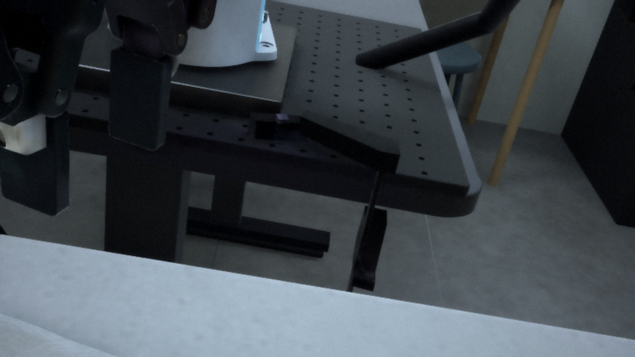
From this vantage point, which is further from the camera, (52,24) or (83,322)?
(83,322)

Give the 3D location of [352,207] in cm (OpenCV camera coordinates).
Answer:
(10.7, 9.0, 205.4)

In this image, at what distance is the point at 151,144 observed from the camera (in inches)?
10.25

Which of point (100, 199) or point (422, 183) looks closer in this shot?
point (422, 183)

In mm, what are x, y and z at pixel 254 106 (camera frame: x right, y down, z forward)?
(-63, -72, 666)

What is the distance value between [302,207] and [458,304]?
54.6 cm

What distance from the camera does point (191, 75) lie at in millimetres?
680

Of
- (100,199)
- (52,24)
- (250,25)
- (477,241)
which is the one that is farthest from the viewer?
(477,241)

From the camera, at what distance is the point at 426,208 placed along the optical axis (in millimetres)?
648

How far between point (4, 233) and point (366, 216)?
0.724 m

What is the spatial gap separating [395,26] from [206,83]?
0.474 meters

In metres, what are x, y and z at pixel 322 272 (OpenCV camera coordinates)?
(0.012, 0.244, 1.752)

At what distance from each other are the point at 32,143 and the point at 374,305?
0.194 meters

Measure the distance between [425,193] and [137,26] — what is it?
0.436m

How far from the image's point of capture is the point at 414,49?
0.827 m

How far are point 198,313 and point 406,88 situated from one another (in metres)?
0.573

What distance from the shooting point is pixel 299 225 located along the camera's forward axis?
1.922m

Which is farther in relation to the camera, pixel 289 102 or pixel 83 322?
pixel 289 102

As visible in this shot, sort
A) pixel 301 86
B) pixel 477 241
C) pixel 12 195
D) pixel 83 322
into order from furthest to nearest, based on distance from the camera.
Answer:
pixel 477 241 → pixel 301 86 → pixel 83 322 → pixel 12 195

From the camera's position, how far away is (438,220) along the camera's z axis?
2.081m

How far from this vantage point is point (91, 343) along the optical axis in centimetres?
28.1

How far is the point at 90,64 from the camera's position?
0.660m

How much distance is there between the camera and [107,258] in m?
0.330
